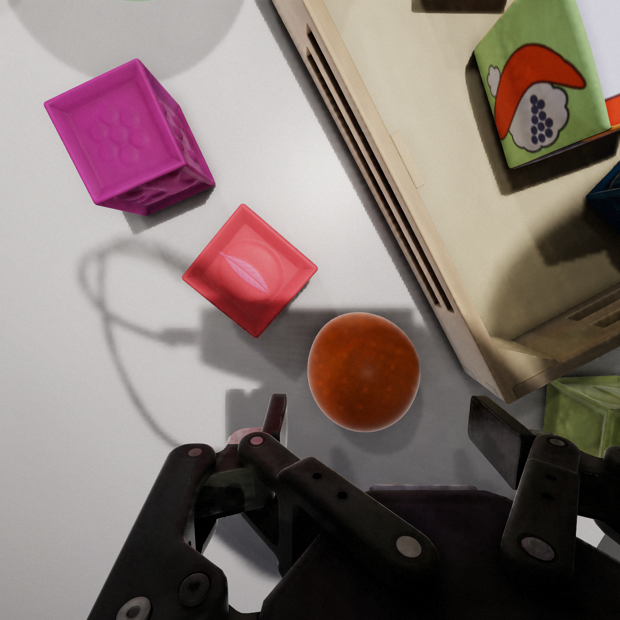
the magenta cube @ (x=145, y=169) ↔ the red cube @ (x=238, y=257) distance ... 6.5 cm
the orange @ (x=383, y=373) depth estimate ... 17.7 cm
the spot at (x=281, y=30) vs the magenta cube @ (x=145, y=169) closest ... the magenta cube @ (x=145, y=169)
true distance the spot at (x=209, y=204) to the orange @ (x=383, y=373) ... 15.9 cm
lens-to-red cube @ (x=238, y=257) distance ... 18.2 cm
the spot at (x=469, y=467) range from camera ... 26.4 cm
